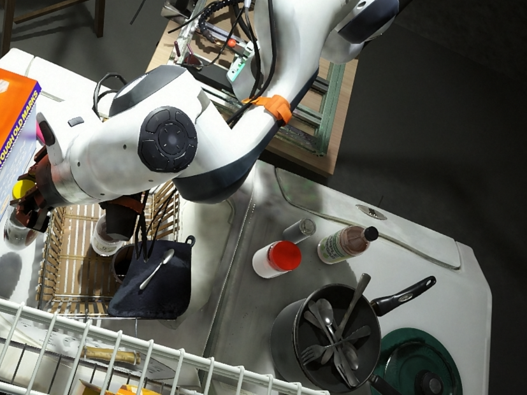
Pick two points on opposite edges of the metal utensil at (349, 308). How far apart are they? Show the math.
Real span ~ 14.4 cm
Opposite edges: (335, 337), (367, 273)
Apparent span = sqrt((367 - 335)**2 + (337 - 273)**2) = 72 px
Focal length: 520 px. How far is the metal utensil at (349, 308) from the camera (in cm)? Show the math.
Distance from the camera = focal length * real span / apparent span = 520 * 14.4 / 72 = 104.0 cm
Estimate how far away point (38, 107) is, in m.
1.17
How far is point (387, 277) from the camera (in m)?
1.28
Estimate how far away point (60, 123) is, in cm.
60.6
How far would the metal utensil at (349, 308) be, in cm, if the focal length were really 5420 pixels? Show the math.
Distance from the camera = focal length * real span / apparent span = 5420 * 14.4 / 72 = 1084.0 cm
